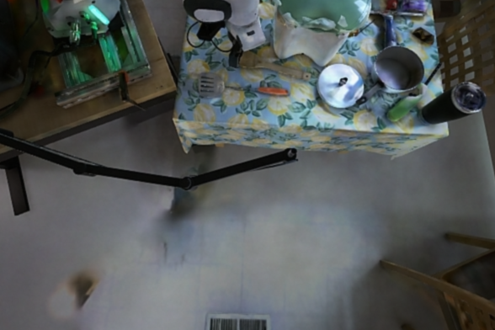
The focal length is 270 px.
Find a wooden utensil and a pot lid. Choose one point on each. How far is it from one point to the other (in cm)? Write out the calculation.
Wooden utensil: at (247, 61), depth ≈ 90.8 cm
Pot lid: at (343, 93), depth ≈ 86.6 cm
Gap across the image ≈ 33.3 cm
Depth gap = 90.8 - 86.6 = 4.2 cm
Distance = √(gap across the image² + depth gap²) = √(33.3² + 4.2²) = 33.6 cm
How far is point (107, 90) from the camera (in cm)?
79.3
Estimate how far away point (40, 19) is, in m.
0.859
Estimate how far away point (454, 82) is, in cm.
174.8
